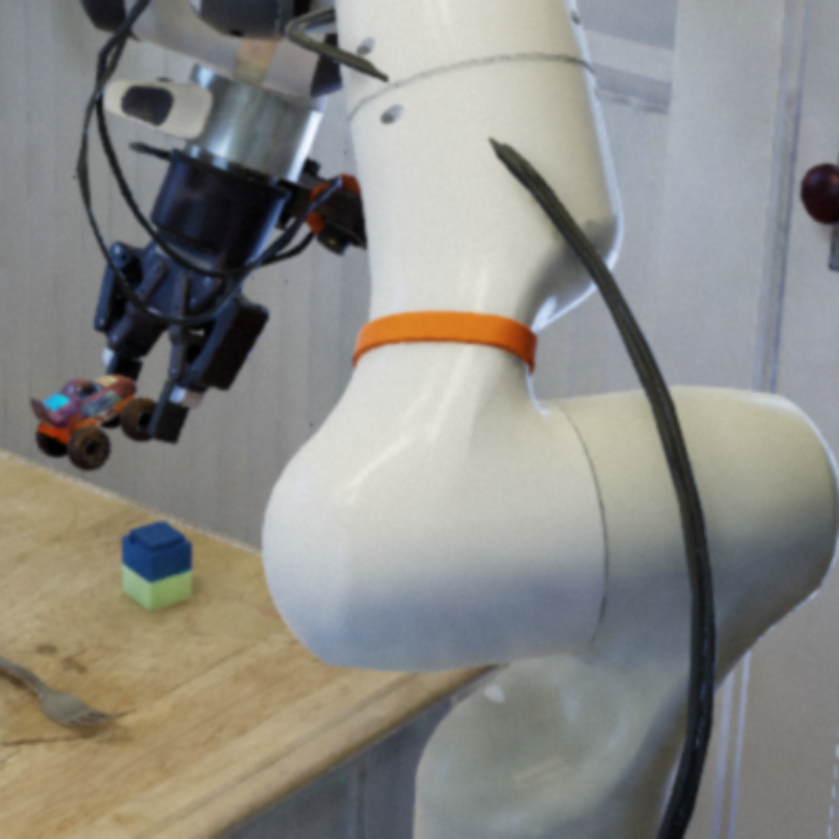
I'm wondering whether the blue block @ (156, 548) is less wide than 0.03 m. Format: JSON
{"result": false}
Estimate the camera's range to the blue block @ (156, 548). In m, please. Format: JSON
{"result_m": 2.0}
